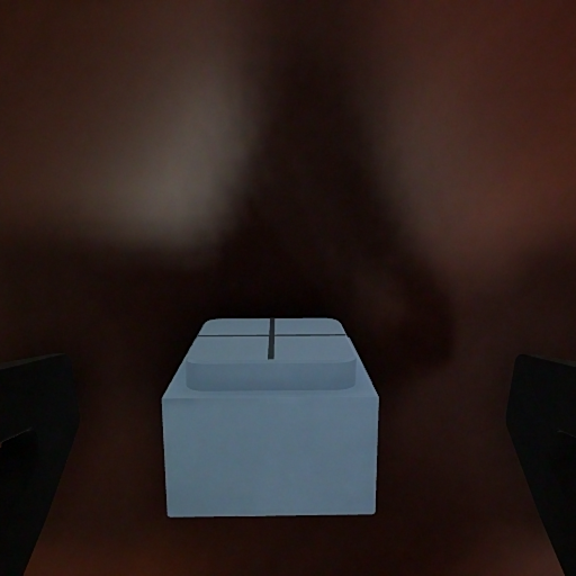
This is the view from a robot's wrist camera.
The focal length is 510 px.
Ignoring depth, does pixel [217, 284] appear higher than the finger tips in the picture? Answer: Yes.
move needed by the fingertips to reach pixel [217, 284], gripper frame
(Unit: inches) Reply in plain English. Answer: 0.6 inches left, 0.5 inches up and 0.7 inches forward to get there.
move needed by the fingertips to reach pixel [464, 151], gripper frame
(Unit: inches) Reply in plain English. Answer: 1.3 inches right, 1.5 inches up and 0.9 inches forward to get there.
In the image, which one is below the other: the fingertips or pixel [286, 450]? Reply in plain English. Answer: In the image, pixel [286, 450] is below the fingertips.
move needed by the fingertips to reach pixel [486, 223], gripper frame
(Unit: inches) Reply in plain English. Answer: 1.5 inches right, 1.0 inches up and 0.8 inches forward to get there.
